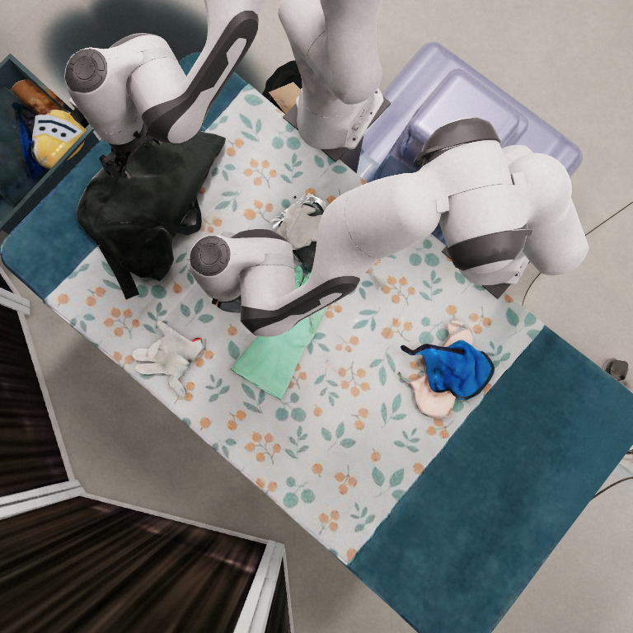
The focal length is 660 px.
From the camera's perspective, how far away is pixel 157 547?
65.93 inches

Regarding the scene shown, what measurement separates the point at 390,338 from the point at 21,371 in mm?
1205

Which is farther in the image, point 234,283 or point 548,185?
point 234,283

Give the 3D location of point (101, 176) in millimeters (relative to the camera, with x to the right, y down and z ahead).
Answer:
(-493, -321, 1505)

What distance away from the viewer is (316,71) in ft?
4.075

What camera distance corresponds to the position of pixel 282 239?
3.718 ft

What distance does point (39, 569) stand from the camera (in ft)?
4.142

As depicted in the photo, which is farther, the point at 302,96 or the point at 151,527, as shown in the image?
the point at 151,527

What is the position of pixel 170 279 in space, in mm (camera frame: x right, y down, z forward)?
(-338, -85, 1517)

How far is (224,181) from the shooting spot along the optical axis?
1.557m

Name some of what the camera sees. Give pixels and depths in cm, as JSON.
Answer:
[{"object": "pink cloth", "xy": [433, 409], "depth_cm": 146.7}, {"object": "white glove", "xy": [169, 358], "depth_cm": 148.0}]

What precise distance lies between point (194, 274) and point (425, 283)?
0.622 metres

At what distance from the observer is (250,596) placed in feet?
4.660

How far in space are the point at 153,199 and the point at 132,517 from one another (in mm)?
1006

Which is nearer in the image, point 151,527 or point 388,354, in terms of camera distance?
point 388,354

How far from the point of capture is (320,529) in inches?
56.26

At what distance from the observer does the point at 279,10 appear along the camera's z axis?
49.18 inches

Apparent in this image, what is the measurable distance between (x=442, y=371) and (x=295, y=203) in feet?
1.679
